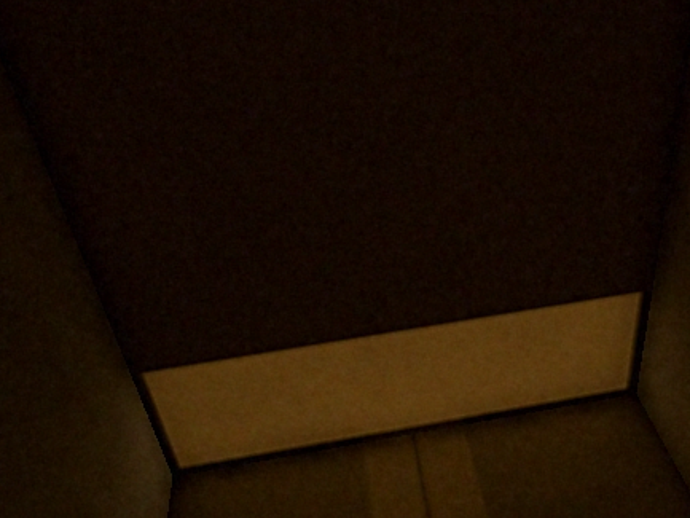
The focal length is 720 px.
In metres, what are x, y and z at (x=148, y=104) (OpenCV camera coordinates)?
(-0.063, -0.050, 0.239)

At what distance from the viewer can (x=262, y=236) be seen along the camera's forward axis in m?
0.27

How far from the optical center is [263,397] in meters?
0.32

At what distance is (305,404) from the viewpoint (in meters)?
0.33

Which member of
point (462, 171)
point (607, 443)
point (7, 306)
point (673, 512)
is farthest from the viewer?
point (607, 443)

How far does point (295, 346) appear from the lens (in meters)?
0.31

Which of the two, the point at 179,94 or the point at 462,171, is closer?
the point at 179,94

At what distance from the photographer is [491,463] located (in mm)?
328

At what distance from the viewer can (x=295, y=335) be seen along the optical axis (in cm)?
30.4

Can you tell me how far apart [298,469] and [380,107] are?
0.18 meters

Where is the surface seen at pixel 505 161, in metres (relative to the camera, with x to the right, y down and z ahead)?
(0.060, -0.036, 0.262)

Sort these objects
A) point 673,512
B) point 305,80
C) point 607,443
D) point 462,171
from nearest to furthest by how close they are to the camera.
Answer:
point 305,80
point 462,171
point 673,512
point 607,443

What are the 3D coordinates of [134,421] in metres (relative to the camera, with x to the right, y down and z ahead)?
(-0.084, 0.065, 0.306)

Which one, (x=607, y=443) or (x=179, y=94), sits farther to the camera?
(x=607, y=443)

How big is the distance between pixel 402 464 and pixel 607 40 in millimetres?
206

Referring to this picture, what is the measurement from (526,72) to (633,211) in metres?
0.08

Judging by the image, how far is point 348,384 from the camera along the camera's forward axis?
32.4 cm

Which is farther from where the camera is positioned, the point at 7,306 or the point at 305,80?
the point at 305,80

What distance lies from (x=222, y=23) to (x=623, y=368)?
0.24 m

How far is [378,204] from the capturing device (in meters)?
0.27

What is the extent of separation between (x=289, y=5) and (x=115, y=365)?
0.15 meters

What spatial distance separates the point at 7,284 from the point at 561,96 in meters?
0.19

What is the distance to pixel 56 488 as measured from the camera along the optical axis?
22.8 cm
